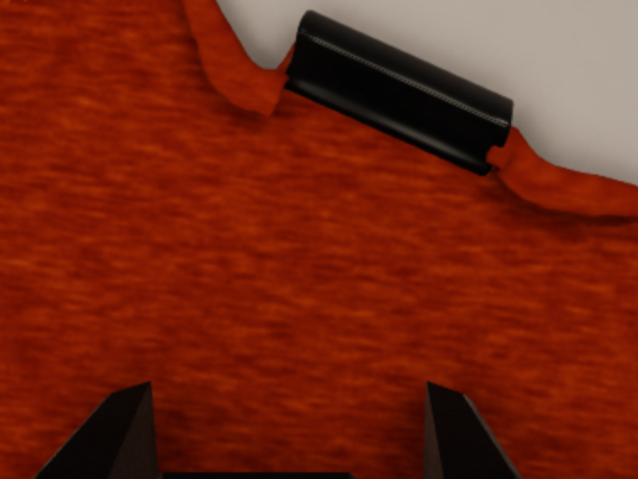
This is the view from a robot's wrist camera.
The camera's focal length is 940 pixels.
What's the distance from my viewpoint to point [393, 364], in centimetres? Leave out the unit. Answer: 20.2
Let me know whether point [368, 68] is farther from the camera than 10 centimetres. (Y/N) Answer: Y
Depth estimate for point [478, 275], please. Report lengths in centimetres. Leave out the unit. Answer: 20.1
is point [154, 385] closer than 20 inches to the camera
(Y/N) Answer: Y
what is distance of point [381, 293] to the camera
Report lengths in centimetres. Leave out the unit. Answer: 20.2
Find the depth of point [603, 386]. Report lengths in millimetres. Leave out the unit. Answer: 200
